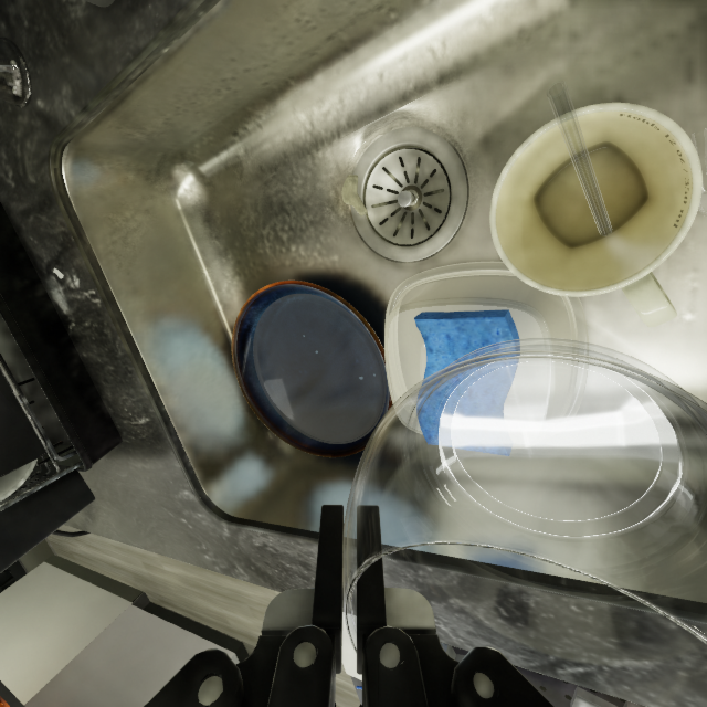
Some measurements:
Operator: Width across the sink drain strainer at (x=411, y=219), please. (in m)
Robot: Roughly 0.081 meters.
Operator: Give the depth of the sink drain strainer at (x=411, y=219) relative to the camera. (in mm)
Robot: Roughly 375 millimeters from the viewpoint.
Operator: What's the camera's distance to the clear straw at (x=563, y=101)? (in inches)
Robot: Around 6.7 inches.
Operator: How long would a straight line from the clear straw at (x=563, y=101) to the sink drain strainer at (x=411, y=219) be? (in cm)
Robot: Around 21.0 centimeters.
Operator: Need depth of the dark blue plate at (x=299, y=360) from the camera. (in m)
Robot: Around 0.457 meters.
